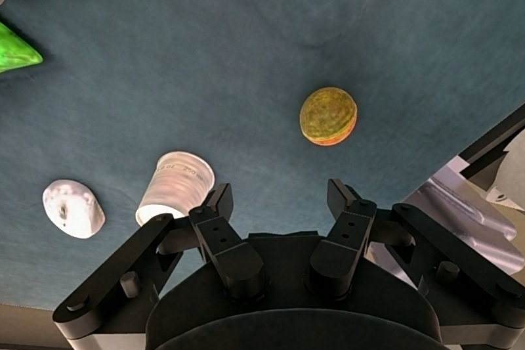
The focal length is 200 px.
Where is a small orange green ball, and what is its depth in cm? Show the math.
Pixel: (328, 118)
Edge pixels: (328, 87), (328, 145)
Span in the image = 145 - 87 = 58 px
Physical span ≈ 5.0 cm
Depth = focal length × physical span / span in the image = 200 × 5.0 / 58 = 17.2 cm
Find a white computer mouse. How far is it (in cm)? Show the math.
Pixel: (73, 211)
Edge pixels: (51, 183), (95, 233)
Span in the image = √((95 - 51)² + (233 - 183)²) = 67 px
Physical span ≈ 9.2 cm
Depth = focal length × physical span / span in the image = 200 × 9.2 / 67 = 27.5 cm
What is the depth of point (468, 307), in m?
0.062
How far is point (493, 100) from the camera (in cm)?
21.6
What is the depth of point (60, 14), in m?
0.168
